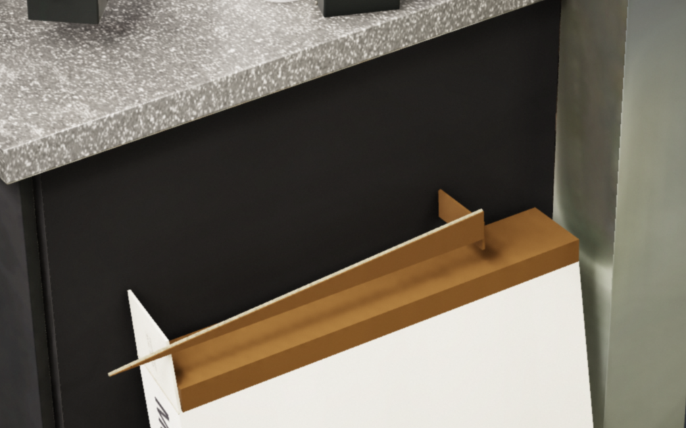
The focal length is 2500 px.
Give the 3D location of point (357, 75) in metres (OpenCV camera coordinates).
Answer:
(0.013, -0.131, 2.357)

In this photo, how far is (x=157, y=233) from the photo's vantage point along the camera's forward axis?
230.6cm

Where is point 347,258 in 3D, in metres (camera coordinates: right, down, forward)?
(0.004, 0.044, 2.462)

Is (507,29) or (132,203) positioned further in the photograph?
(507,29)

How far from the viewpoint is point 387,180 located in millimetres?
2444

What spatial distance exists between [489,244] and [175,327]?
1.124ft

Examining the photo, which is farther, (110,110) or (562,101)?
(562,101)

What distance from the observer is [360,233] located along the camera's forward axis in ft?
8.061

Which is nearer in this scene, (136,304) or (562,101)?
(136,304)

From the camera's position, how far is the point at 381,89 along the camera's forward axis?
2.383 metres

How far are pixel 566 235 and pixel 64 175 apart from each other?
566 mm

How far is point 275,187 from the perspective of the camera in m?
2.363

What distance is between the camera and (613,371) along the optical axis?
103.14 inches

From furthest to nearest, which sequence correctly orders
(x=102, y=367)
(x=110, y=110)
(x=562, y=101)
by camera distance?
1. (x=562, y=101)
2. (x=102, y=367)
3. (x=110, y=110)

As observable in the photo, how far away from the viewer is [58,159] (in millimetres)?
2181

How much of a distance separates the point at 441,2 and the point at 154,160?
0.317m

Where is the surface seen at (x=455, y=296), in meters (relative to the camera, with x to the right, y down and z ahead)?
(0.111, 0.081, 2.448)

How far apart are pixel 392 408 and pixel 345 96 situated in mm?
320

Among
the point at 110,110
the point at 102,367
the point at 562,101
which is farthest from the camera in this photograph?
the point at 562,101

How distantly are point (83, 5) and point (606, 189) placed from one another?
1.918 ft

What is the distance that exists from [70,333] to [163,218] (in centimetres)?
13.6

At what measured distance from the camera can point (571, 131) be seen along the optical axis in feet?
8.283

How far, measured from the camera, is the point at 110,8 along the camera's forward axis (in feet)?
7.721
